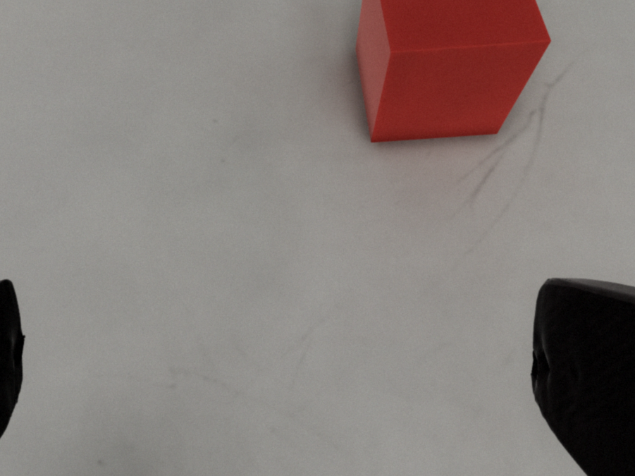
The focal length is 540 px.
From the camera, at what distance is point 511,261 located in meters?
0.20

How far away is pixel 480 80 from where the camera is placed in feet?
0.61

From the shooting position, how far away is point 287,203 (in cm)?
20.2

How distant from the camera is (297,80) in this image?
0.23 meters

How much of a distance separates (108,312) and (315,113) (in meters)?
0.11

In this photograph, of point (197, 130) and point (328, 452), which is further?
point (197, 130)

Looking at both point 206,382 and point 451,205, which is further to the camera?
point 451,205

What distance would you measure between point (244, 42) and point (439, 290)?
0.445 ft

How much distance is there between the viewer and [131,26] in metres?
0.24

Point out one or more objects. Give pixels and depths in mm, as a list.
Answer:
- red cube [469, 29]: 173 mm

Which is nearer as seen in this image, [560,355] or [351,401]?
[560,355]

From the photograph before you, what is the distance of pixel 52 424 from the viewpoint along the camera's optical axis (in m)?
0.17

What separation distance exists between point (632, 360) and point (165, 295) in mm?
146

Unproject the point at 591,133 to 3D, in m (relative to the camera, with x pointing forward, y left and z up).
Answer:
(0.220, -0.107, 0.041)

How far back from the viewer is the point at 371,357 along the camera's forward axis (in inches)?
7.11

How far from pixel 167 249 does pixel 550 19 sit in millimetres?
194

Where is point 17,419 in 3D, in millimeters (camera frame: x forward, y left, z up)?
(167, 96, -58)

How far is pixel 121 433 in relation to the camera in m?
0.17
